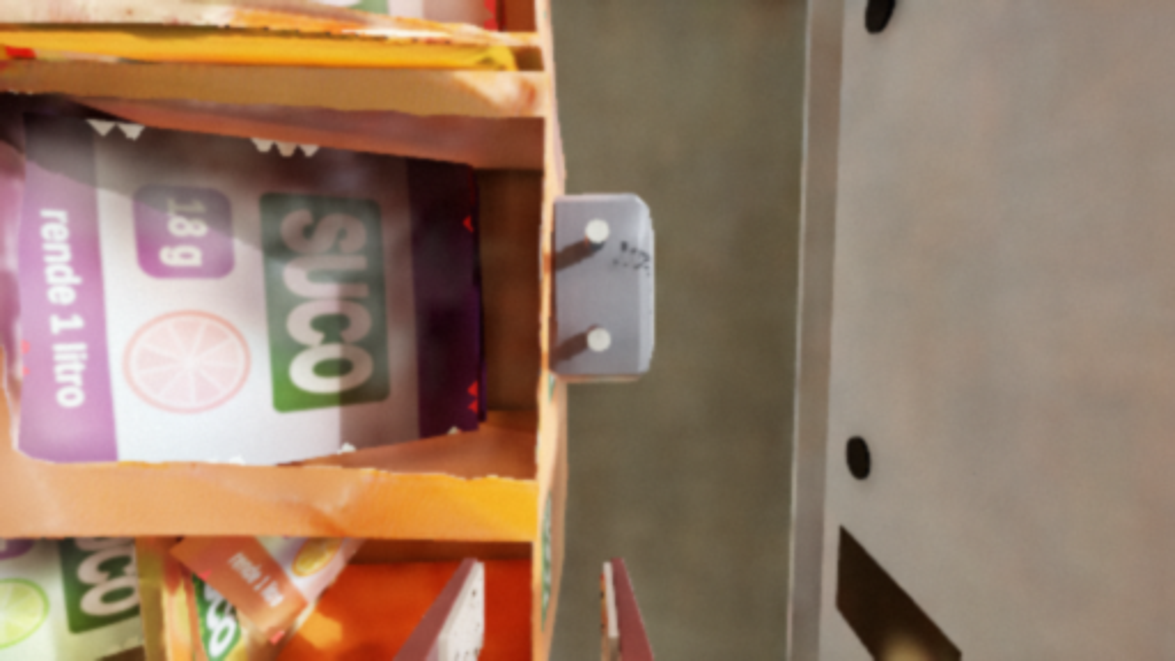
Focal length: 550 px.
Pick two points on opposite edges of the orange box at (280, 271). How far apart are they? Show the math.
Actual span ≈ 8.6 cm
Edges: (278, 534), (282, 67)
Apparent span = √((282 − 278)² + (534 − 67)²) = 467 px
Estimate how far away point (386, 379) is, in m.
0.15
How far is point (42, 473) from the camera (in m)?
0.10
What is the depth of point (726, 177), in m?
0.40
